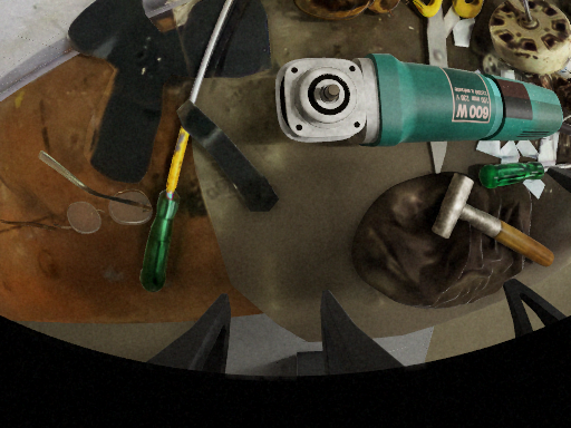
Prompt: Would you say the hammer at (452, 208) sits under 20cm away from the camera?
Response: no

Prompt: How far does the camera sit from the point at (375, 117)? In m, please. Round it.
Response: Its depth is about 0.19m.

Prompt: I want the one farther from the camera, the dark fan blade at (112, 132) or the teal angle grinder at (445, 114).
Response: I think the dark fan blade.

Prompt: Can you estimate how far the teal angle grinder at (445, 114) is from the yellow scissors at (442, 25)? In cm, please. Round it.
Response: Straight line: 13cm.

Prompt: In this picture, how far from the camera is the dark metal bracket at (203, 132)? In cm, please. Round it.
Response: I'd say 25cm.

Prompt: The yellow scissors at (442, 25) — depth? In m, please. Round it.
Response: 0.23m.

